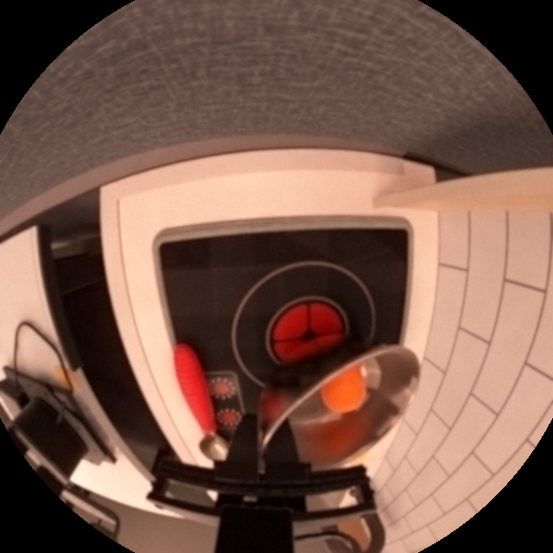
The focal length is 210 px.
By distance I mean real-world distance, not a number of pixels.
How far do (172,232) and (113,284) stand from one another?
6.7 centimetres

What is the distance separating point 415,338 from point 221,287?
0.605 feet

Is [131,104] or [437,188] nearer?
[131,104]

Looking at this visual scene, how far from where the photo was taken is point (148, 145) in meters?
0.101

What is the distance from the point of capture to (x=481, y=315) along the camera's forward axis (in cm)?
11.2

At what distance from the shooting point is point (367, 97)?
6.9cm

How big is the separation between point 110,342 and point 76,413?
21.1cm

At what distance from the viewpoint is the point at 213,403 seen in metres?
0.155

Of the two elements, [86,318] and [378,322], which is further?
[86,318]

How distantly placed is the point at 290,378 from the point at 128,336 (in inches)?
5.25

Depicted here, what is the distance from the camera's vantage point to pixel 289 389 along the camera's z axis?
9.6 cm

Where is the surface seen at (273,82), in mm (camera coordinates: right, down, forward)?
(-1, -80, 63)

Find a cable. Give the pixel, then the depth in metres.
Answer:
(41, 333), 0.122 metres

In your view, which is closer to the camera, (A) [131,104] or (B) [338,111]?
(A) [131,104]

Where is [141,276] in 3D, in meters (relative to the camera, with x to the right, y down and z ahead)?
(-0.098, 0.000, 0.134)

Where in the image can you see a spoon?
[192,386]

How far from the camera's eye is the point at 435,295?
0.168 metres

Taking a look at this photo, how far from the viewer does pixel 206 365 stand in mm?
147

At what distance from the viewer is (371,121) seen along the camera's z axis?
9.3 cm
